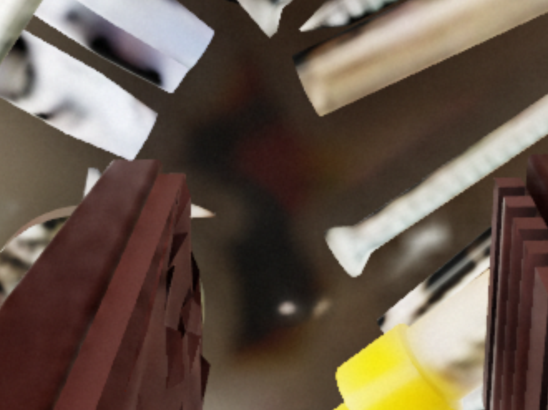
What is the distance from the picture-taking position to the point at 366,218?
5.35 inches

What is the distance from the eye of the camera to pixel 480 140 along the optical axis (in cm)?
13.2

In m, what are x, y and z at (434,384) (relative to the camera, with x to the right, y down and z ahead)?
(0.021, 0.024, 0.130)

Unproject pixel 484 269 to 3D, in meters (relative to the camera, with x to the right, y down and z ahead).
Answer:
(0.030, 0.009, 0.138)

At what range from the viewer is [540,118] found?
0.423 feet

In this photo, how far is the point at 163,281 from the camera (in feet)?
0.21

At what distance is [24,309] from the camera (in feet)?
0.18

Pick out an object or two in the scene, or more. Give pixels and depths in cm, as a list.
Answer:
- long screw (503, 143): 13.0 cm

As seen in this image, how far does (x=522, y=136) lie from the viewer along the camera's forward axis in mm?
130

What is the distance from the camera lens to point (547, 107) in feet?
0.42

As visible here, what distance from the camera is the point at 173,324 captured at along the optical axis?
0.07 metres
